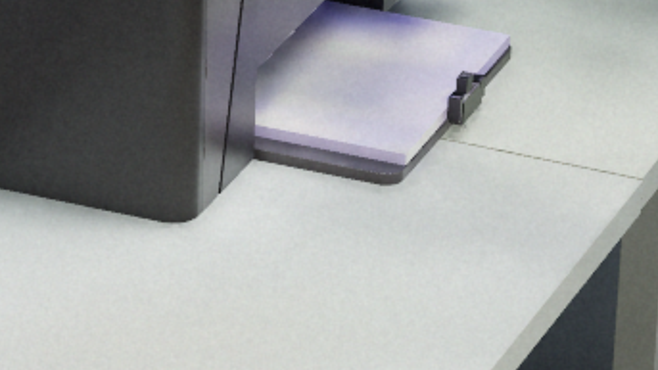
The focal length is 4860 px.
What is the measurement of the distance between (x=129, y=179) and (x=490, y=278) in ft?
0.820

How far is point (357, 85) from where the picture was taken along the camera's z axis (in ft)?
11.085

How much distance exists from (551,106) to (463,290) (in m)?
0.292

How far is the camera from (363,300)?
10.268 feet

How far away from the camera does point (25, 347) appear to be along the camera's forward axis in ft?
10.028

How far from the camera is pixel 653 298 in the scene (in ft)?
14.208

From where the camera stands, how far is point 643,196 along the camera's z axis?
331.5 centimetres

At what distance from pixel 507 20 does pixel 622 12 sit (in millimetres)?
87

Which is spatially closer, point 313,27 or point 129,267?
point 129,267

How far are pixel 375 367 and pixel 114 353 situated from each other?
16.4cm

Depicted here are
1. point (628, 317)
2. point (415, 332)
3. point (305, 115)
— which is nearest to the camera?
point (415, 332)

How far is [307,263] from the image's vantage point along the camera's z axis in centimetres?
317.3

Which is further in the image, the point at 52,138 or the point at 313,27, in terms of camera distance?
the point at 313,27

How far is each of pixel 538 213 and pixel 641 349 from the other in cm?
112.3

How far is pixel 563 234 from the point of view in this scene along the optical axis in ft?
10.574

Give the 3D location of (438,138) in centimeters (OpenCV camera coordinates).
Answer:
(7.5, -3.2, 334.1)

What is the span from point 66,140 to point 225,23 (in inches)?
5.17

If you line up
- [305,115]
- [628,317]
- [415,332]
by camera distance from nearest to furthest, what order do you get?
[415,332] < [305,115] < [628,317]

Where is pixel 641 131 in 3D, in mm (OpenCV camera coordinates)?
(217, -37, 3370)

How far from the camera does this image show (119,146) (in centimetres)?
320.3

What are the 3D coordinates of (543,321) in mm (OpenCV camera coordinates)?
(139, 88, 3141)

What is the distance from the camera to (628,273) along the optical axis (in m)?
4.330
